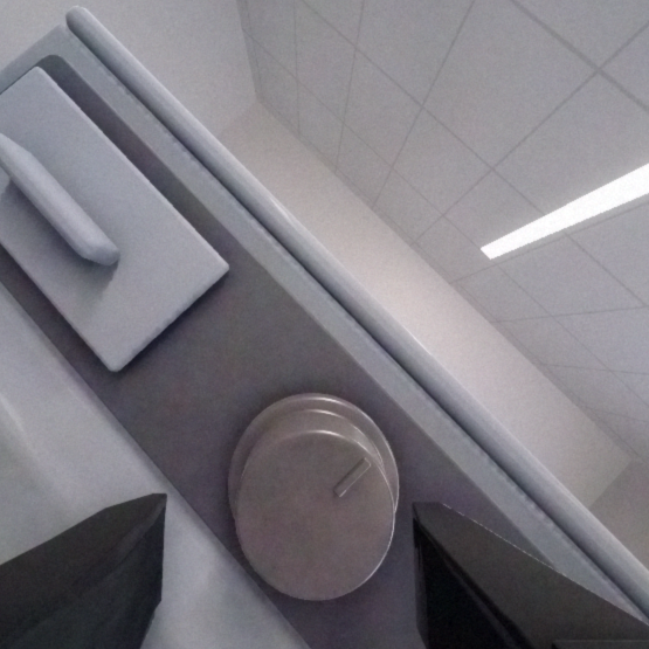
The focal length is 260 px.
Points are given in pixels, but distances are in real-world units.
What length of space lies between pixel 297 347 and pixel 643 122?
187.2cm

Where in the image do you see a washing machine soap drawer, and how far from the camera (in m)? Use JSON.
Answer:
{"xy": [106, 227], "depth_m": 0.077}

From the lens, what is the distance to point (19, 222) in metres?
0.074

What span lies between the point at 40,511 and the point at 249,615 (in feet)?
0.213

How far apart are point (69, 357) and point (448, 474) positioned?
0.413 ft

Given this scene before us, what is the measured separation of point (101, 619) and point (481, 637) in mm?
53

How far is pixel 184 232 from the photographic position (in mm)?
79

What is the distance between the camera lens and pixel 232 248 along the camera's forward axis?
0.277ft

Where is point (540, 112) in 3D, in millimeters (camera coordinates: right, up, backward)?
(1035, 1050, -1349)

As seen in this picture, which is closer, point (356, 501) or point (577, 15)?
point (356, 501)

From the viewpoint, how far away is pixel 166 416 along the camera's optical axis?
0.262ft

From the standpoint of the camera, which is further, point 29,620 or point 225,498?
point 225,498

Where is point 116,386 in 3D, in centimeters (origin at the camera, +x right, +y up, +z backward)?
(-6.8, -1.9, -7.9)

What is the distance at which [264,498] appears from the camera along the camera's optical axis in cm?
6.4

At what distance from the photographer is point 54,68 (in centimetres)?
8.2

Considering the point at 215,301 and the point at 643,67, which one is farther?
the point at 643,67

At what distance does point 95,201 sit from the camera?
7.7cm

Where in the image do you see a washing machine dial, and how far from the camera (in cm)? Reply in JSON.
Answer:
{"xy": [295, 499], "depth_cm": 6.4}

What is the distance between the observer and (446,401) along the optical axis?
0.292 ft
